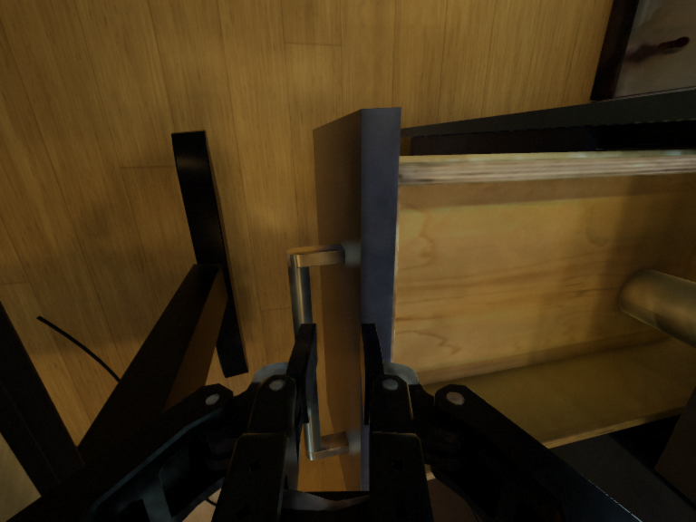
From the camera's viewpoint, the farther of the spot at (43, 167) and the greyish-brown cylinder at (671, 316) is the spot at (43, 167).
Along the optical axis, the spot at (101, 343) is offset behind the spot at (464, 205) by 0.575 m.
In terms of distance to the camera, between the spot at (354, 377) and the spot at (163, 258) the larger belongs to the spot at (163, 258).
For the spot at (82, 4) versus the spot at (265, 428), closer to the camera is the spot at (265, 428).
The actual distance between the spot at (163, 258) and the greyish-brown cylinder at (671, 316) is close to 0.977 m.
